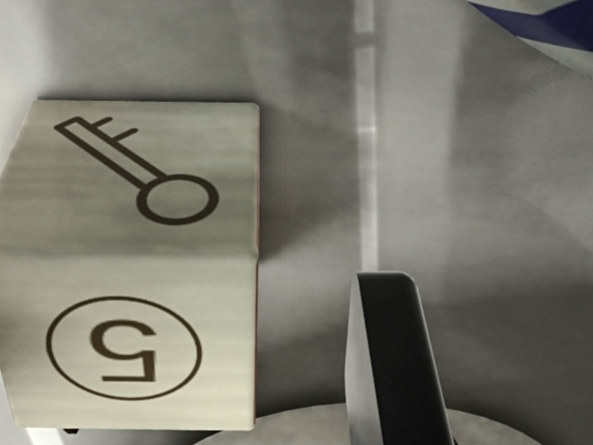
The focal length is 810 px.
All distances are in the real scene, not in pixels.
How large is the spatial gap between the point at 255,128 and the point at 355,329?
3.0cm

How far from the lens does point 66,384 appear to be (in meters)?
0.10

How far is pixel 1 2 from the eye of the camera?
0.319 ft

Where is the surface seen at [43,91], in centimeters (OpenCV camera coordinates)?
(-3.4, -1.7, 10.6)

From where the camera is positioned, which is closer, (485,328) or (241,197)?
(241,197)

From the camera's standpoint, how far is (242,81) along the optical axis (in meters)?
0.11

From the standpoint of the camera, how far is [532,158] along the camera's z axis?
116mm

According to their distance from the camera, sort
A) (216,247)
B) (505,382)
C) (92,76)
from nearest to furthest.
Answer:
(216,247) → (92,76) → (505,382)

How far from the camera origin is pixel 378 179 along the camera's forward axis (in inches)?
4.61

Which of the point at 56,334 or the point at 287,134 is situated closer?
the point at 56,334

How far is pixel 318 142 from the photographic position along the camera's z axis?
0.11 meters

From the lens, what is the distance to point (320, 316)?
135 mm

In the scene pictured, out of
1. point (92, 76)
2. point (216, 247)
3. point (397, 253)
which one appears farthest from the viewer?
point (397, 253)

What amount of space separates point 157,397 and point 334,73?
4.7cm

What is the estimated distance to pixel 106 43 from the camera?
0.333 ft

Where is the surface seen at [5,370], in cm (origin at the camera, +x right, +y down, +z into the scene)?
(-3.4, 1.7, 9.4)

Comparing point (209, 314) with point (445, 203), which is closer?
point (209, 314)

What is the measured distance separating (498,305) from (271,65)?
0.06 m

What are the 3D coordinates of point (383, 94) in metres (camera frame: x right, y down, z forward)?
(0.012, -0.017, 0.108)

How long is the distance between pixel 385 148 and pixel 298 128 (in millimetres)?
13

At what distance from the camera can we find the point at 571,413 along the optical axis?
0.15m
